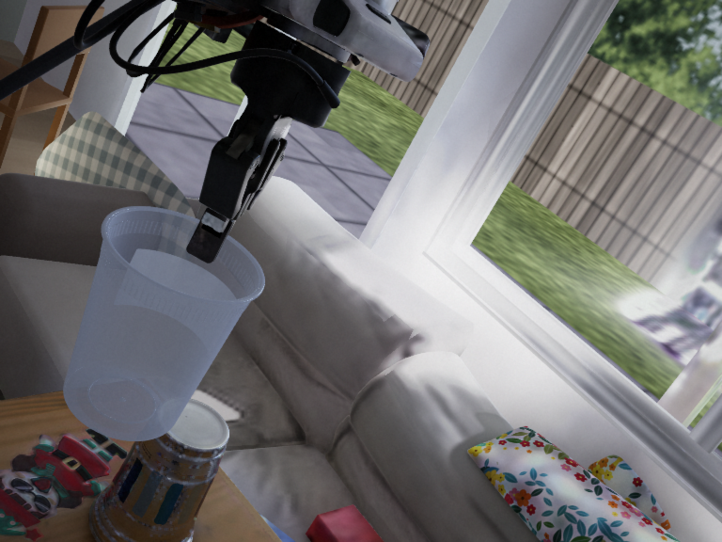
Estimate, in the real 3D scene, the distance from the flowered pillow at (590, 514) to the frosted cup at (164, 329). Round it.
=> 4 feet
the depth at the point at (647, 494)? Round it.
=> 6 feet
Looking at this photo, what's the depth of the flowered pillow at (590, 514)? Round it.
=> 5 feet
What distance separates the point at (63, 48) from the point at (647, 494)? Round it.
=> 5 feet
